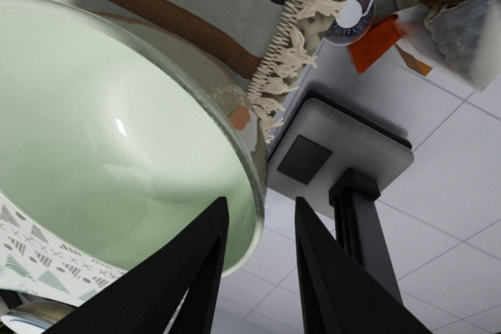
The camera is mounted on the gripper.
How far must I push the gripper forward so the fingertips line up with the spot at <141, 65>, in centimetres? 7 centimetres
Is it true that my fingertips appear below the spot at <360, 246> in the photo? no
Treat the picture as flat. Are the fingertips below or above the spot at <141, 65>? below
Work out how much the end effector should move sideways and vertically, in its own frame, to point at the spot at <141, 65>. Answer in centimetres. left: 8 centimetres and up: 5 centimetres
